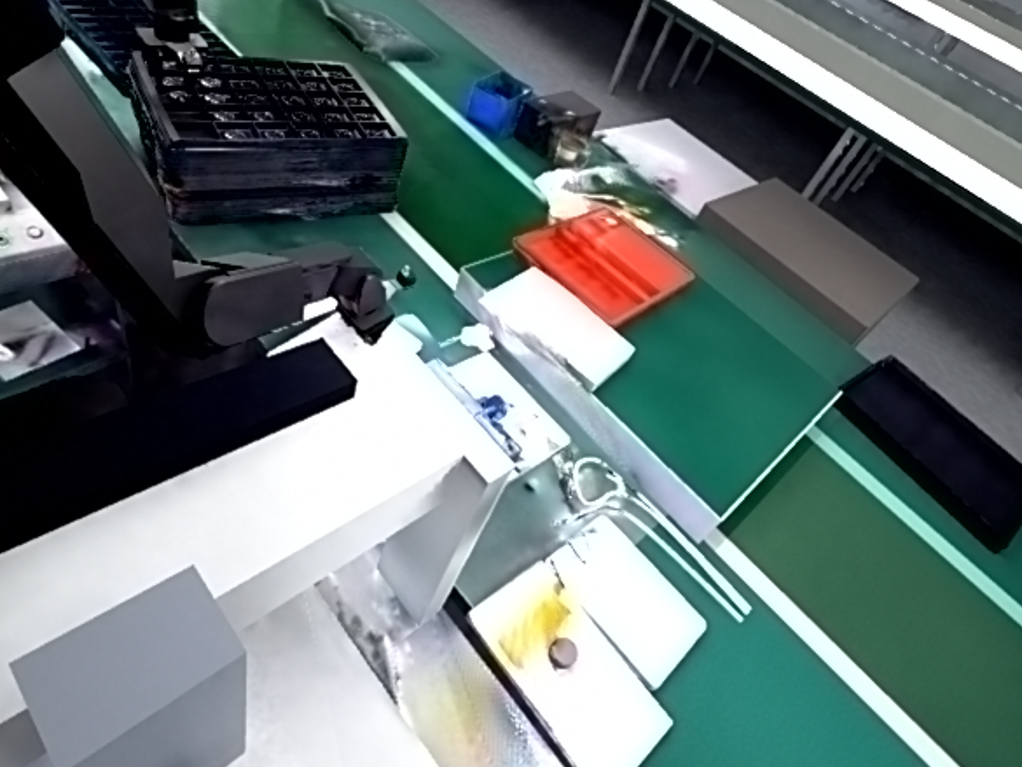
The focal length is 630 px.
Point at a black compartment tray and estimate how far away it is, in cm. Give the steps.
Position in the image: (173, 121)
Endpoints: (145, 100), (380, 100)
Apparent size = 380 - 145 = 235 px
Real size ≈ 46.7 cm
Depth = focal length × real size / apparent size = 630 × 46.7 / 235 = 125.2 cm
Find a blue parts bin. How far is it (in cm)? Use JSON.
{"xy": [502, 107], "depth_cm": 187.5}
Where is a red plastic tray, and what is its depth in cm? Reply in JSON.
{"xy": [628, 262], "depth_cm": 146.7}
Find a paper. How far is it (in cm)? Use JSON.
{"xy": [32, 348], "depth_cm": 151.9}
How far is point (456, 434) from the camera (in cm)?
64.9
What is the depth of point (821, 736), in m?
0.955
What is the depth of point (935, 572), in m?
1.267
